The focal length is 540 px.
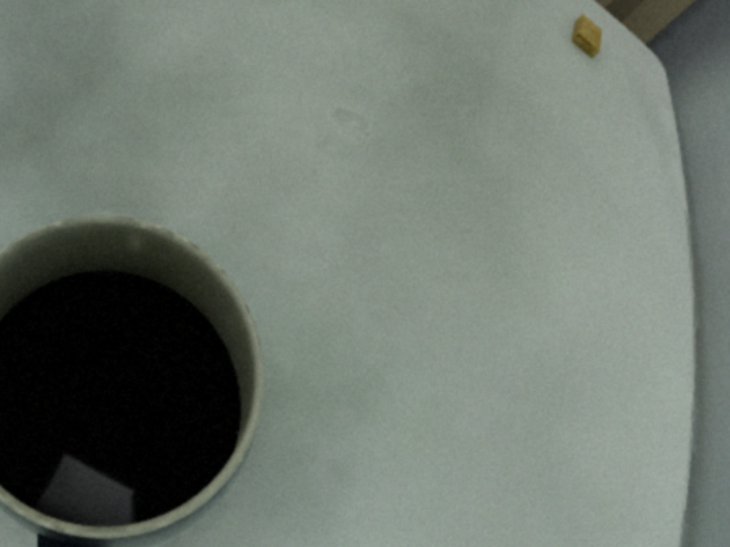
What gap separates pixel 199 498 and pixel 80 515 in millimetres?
50

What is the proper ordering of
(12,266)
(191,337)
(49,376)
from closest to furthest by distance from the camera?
(12,266) < (49,376) < (191,337)

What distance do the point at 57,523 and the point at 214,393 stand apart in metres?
0.070

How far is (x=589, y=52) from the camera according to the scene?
0.484 meters

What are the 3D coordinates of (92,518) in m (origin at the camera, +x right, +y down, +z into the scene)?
(-0.075, 0.066, 0.125)

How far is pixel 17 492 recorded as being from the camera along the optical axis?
4.65 inches

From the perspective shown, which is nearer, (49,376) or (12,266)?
(12,266)

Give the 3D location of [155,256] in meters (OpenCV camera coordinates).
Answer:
(-0.058, -0.005, 0.143)

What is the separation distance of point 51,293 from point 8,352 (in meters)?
0.023

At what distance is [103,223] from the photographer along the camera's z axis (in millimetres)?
122

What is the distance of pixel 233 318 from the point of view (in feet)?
0.455

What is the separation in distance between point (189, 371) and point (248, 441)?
0.049 m

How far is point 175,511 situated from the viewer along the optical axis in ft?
0.333

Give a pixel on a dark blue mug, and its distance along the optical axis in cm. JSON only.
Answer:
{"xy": [90, 358], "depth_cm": 14.3}

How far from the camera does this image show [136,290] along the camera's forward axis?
6.23 inches

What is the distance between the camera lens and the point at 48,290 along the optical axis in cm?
14.6

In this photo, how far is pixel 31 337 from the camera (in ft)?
0.452

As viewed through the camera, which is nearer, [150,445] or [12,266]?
[12,266]
